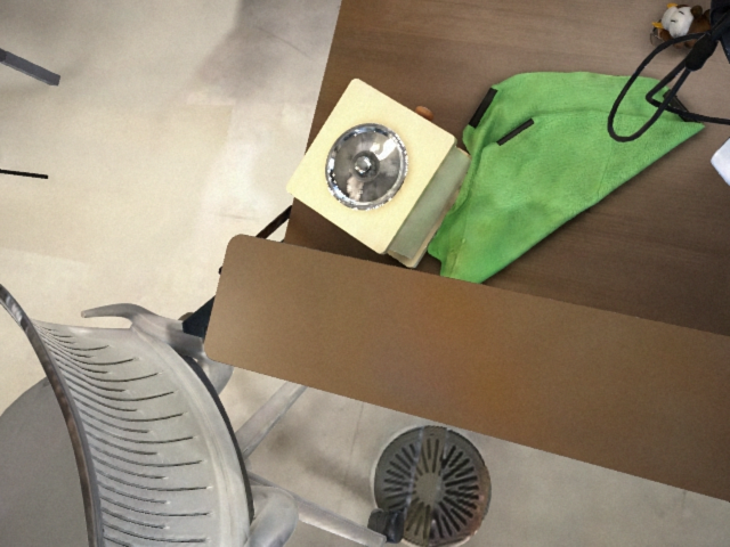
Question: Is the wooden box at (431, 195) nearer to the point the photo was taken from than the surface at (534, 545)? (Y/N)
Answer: Y

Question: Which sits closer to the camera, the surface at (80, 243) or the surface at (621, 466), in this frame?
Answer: The surface at (621, 466)

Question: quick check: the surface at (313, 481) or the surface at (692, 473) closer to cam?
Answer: The surface at (692, 473)

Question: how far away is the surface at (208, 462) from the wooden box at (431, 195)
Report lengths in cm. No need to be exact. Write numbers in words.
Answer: Fifty-eight centimetres

